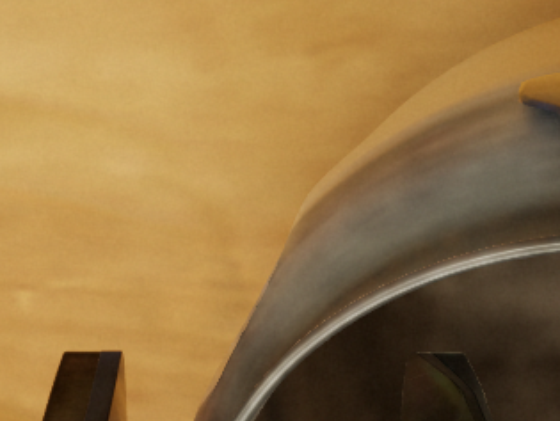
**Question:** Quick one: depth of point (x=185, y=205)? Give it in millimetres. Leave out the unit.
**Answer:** 210

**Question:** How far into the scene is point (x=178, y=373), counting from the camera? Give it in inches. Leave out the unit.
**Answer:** 8.8

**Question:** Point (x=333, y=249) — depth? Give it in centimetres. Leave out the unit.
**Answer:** 13.4

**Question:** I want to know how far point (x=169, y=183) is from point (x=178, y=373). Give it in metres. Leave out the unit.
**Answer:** 0.035

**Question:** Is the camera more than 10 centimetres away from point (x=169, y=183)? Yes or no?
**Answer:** Yes

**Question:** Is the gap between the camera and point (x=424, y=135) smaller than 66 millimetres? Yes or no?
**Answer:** No

